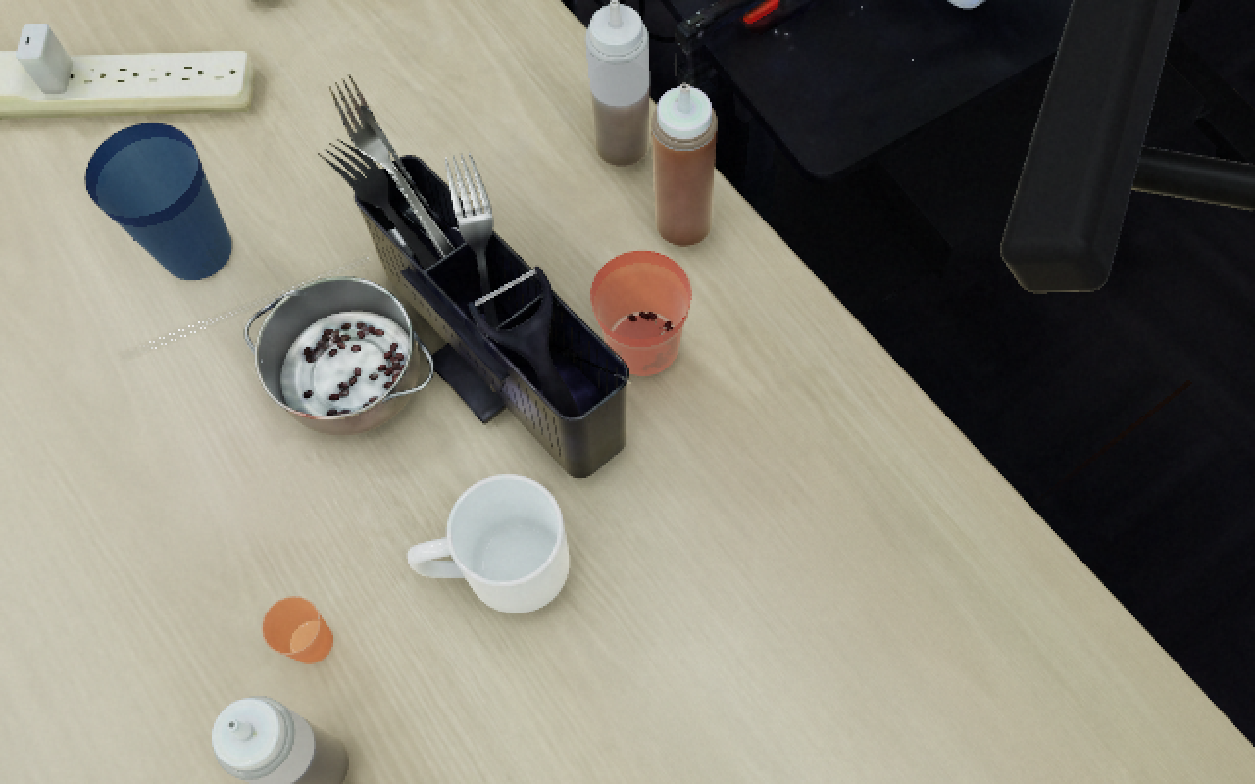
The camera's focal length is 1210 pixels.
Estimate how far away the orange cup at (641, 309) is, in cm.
94.9
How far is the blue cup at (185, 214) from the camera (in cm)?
93.2
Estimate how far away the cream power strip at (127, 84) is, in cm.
107.1
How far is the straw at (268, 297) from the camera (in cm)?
95.3
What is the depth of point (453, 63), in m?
1.086
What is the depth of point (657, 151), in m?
0.895
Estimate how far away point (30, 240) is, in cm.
102.3
